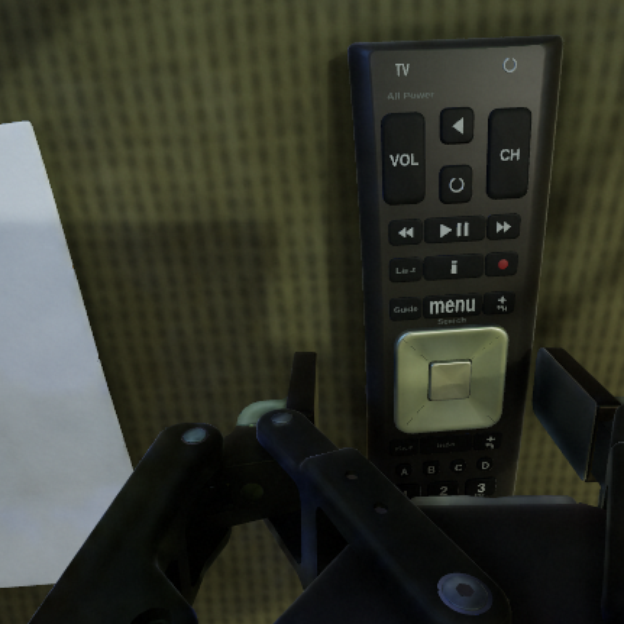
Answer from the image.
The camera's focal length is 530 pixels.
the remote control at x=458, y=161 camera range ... 14 cm
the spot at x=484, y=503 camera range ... 9 cm
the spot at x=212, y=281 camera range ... 17 cm
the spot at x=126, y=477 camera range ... 19 cm
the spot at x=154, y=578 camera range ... 8 cm
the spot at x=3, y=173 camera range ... 16 cm
